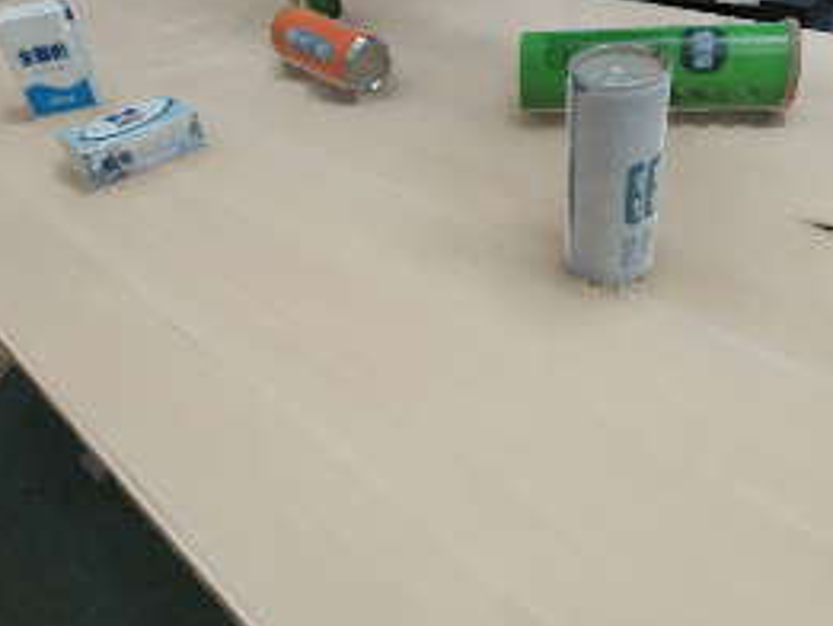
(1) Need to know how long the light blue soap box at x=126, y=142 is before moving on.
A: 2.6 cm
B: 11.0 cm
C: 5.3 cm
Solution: B: 11.0 cm
